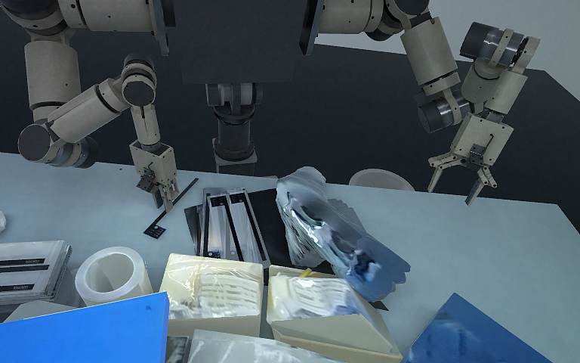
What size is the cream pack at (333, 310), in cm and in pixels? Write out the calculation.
Actual span ≈ 23.0 cm
Endpoints: (267, 299), (384, 320)
Span in pixels = √((384 - 267)² + (320 - 299)²) = 119 px
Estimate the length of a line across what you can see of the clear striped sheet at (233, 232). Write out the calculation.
Actual span ≈ 10.4 cm
Endpoints: (216, 237), (258, 227)
Span in pixels = √((258 - 216)² + (237 - 227)²) = 43 px
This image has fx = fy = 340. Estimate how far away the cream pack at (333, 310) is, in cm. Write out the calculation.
Depth = focal length · actual span / span in pixels = 340 · 23.0 / 119 = 65.7 cm
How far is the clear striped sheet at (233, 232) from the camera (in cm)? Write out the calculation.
Depth = focal length · actual span / span in pixels = 340 · 10.4 / 43 = 82.2 cm
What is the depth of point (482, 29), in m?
0.629
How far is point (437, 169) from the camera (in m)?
0.734
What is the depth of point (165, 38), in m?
0.750
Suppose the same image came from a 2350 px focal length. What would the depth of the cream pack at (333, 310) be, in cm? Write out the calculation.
Depth = focal length · actual span / span in pixels = 2350 · 23.0 / 119 = 454.2 cm
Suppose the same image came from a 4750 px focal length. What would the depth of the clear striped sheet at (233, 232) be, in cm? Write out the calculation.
Depth = focal length · actual span / span in pixels = 4750 · 10.4 / 43 = 1148.8 cm
